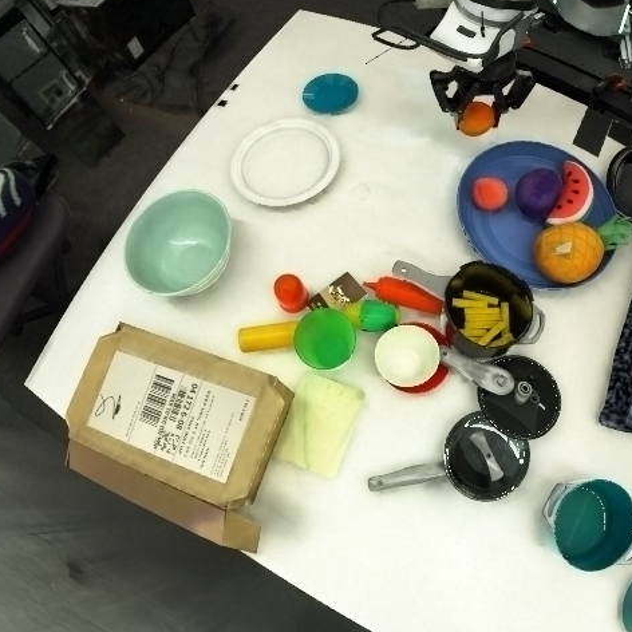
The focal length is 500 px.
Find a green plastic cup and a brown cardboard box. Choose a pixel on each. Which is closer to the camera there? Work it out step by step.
Green plastic cup: pixel (331, 348), depth ≈ 68.0 cm
Brown cardboard box: pixel (216, 429), depth ≈ 56.7 cm
Depths: 56.7 < 68.0
Closer to the camera: brown cardboard box
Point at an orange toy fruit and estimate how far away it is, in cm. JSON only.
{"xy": [481, 121], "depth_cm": 59.2}
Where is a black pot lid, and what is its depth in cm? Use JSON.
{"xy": [518, 390], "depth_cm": 58.3}
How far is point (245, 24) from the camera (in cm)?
187.8
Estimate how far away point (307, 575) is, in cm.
62.1
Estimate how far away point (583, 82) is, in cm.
75.4
